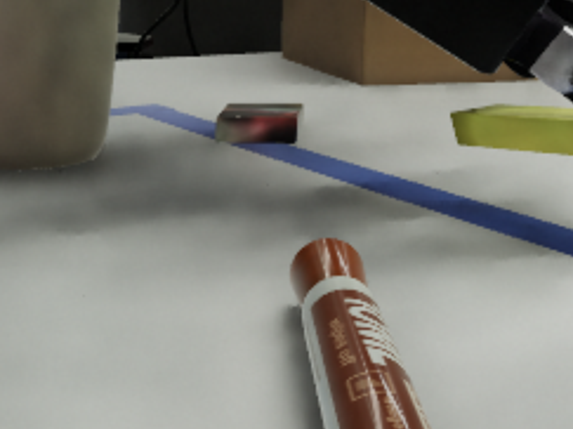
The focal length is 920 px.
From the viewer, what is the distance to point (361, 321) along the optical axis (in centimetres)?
17.8

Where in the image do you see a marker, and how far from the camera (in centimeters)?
(383,427), 13.9 centimeters

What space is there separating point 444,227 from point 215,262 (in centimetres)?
8.2

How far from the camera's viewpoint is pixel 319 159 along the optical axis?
1.342 ft

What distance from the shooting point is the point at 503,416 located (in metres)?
0.178

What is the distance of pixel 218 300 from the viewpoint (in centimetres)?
24.1

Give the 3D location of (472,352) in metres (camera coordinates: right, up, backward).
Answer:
(0.043, -0.031, -0.208)

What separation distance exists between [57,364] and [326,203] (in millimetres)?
149

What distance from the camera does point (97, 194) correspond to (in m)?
0.348

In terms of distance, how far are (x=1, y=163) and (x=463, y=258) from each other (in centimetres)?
20.1

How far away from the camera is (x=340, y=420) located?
148mm

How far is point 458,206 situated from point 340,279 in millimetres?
140

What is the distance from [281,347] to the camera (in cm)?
21.2

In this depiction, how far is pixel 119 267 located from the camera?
267 millimetres

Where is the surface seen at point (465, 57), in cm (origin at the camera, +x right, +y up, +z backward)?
(4.9, 4.3, -24.8)
